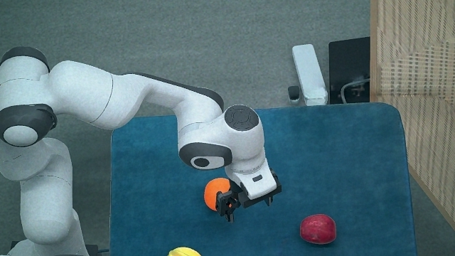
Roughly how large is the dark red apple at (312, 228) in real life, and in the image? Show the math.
Real span ≈ 8.1 cm
Endpoints: (300, 228), (335, 228)
Span in pixels = 335 − 300 = 35 px
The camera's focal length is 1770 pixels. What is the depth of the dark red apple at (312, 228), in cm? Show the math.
Depth = focal length × real span ÷ span in pixels = 1770 × 8.1 ÷ 35 = 409.6 cm
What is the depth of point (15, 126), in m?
3.460
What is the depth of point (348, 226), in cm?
411.3
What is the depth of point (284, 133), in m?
4.294
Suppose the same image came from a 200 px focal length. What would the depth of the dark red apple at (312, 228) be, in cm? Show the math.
Depth = focal length × real span ÷ span in pixels = 200 × 8.1 ÷ 35 = 46.3 cm
